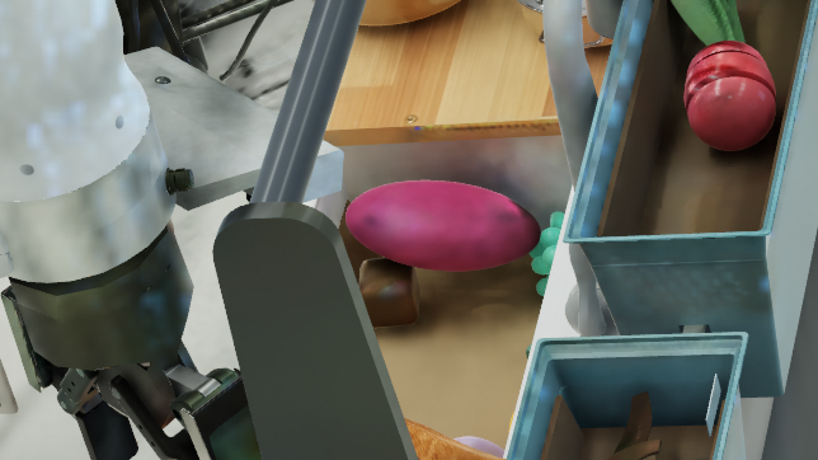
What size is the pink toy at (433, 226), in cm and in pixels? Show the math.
True size ≈ 10.4 cm
Opposite edges: (348, 226), (539, 226)
Size in the image = 539 - 348 = 191 px
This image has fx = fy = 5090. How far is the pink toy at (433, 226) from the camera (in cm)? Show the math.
Distance from the camera = focal length × true size / size in the image = 5090 × 10.4 / 191 = 277.2 cm
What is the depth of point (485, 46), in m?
2.809
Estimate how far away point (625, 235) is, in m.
2.464
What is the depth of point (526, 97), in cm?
276.8
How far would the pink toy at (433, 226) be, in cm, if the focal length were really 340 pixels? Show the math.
Distance from the camera = focal length × true size / size in the image = 340 × 10.4 / 191 = 18.5 cm
